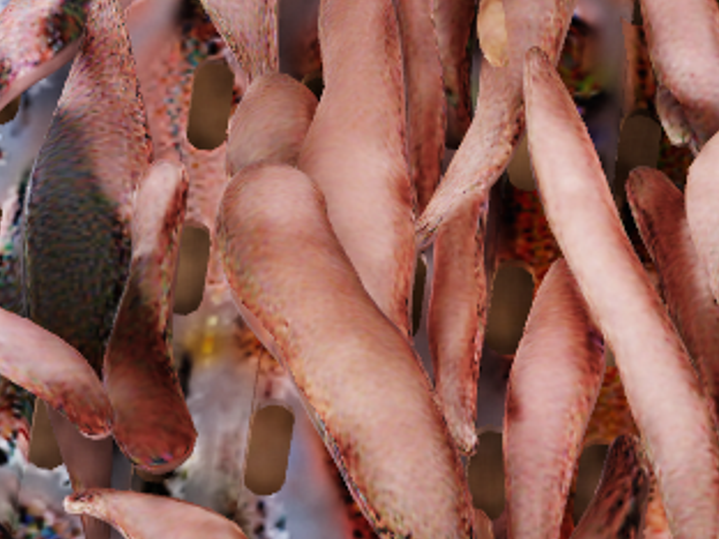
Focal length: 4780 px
From this vantage point, how far off is the spot at (351, 125)? A rough figure will do.
=> 39 inches
From this vantage point, how far off is the spot at (598, 199)? A rough figure will do.
=> 38 inches
From this vantage point, how far off is the spot at (300, 321)? A rough figure will do.
=> 37 inches
